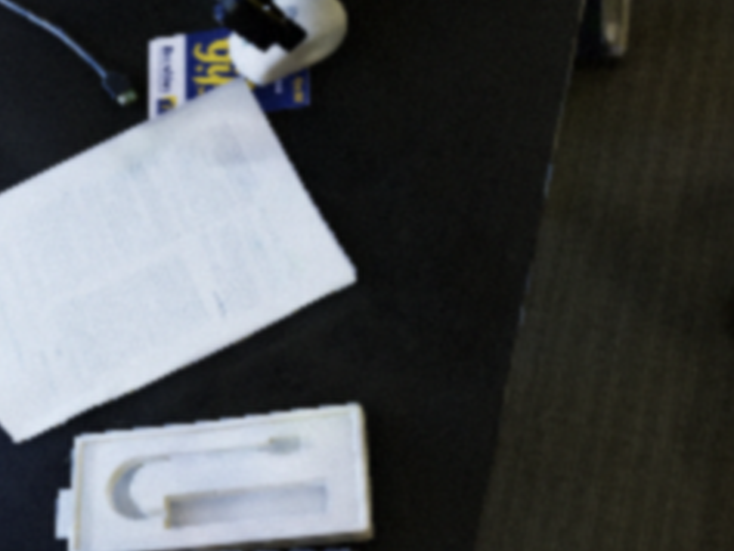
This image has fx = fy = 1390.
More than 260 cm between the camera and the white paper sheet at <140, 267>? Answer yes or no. No.
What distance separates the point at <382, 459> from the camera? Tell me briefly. About 95.2 cm from the camera.
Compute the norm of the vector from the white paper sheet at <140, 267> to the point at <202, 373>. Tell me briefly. About 10.6 cm apart.
